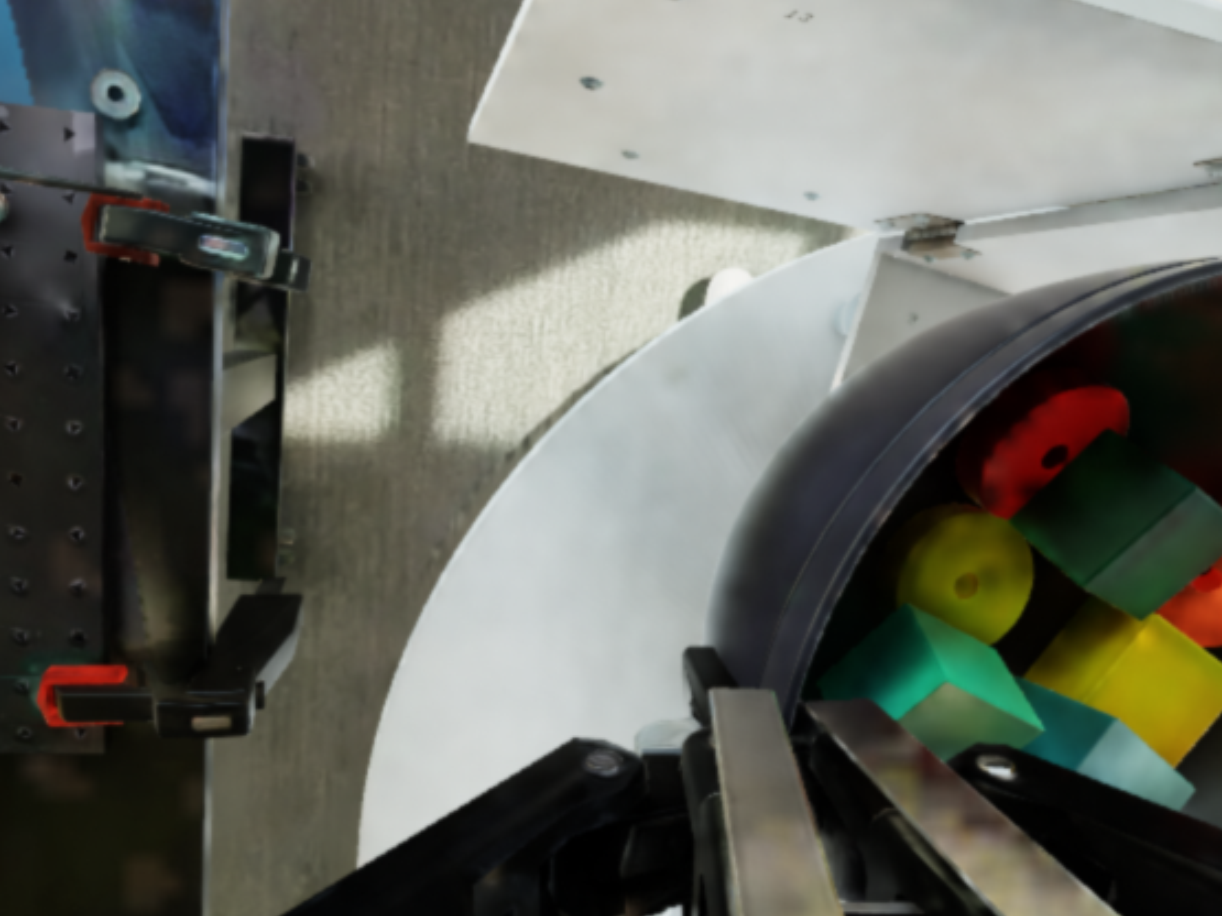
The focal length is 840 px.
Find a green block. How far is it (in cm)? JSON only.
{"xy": [1121, 498], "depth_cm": 17.7}
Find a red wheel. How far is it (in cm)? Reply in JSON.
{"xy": [1046, 421], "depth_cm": 17.9}
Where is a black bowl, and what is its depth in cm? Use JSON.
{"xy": [842, 448], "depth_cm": 14.3}
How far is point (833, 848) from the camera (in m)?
0.119
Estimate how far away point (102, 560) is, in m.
0.401
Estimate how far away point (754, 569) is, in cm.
15.1
